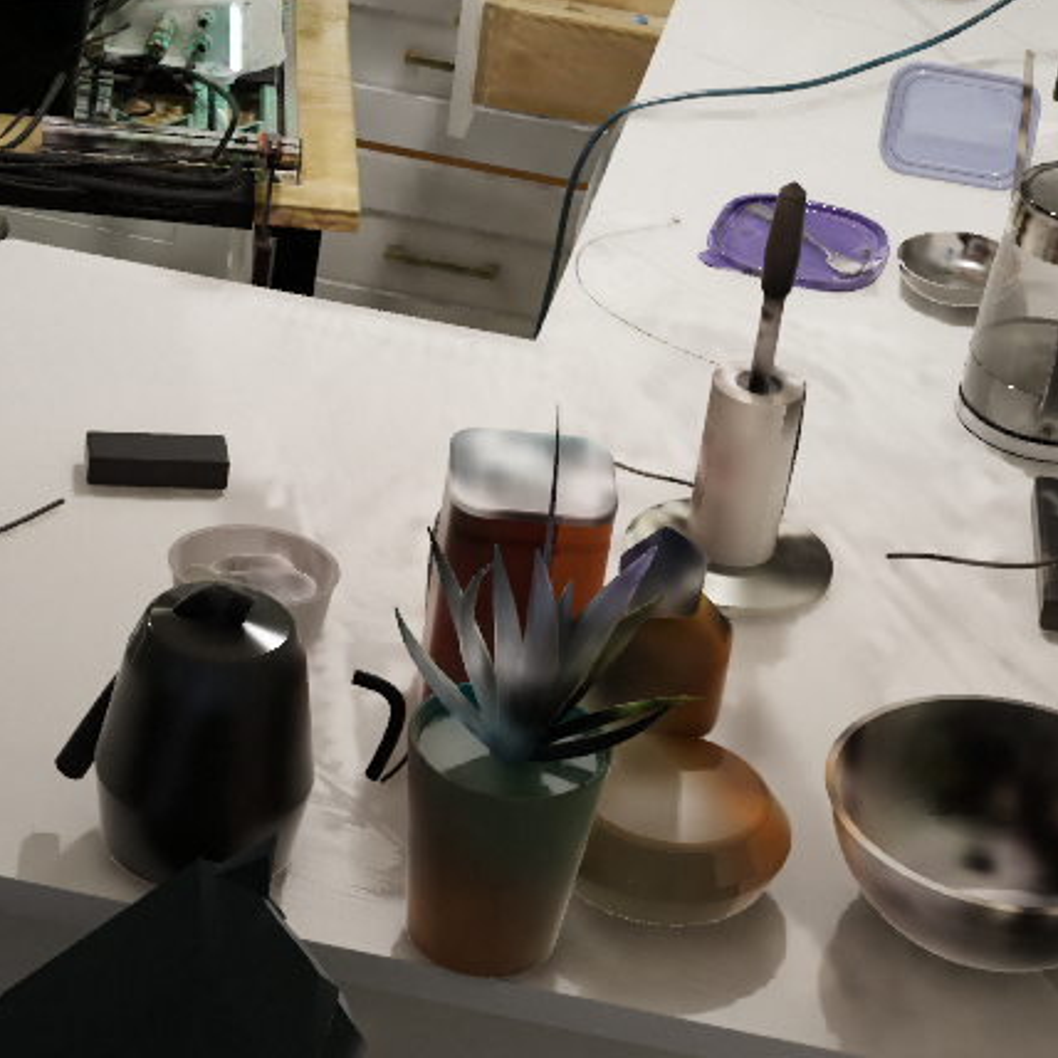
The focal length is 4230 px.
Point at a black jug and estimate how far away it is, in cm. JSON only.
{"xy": [233, 658], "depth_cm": 302.6}
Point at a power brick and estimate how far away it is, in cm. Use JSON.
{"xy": [152, 468], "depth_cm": 357.8}
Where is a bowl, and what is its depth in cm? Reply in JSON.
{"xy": [920, 784], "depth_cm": 326.8}
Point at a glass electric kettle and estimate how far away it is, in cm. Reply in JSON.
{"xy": [1046, 315], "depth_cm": 375.6}
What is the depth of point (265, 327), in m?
3.856
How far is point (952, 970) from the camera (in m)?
3.145
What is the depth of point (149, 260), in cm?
550.5
